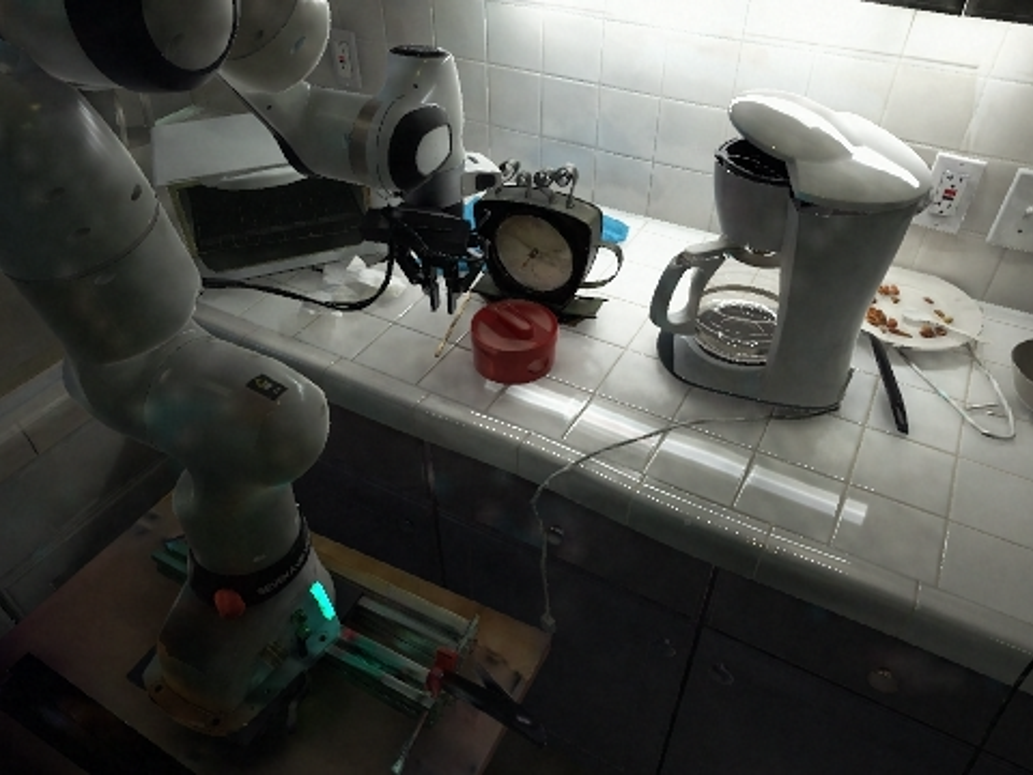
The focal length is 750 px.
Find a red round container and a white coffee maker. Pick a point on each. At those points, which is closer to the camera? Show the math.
Red round container: pixel (506, 345), depth ≈ 100.7 cm
White coffee maker: pixel (831, 259), depth ≈ 81.4 cm
Comparison: 81.4 < 100.7
Closer: white coffee maker
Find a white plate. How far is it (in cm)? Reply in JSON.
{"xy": [924, 283], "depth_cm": 117.8}
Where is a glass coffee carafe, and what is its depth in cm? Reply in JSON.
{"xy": [730, 270], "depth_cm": 93.1}
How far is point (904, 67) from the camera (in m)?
1.037
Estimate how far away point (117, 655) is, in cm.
89.3
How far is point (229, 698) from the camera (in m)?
0.773
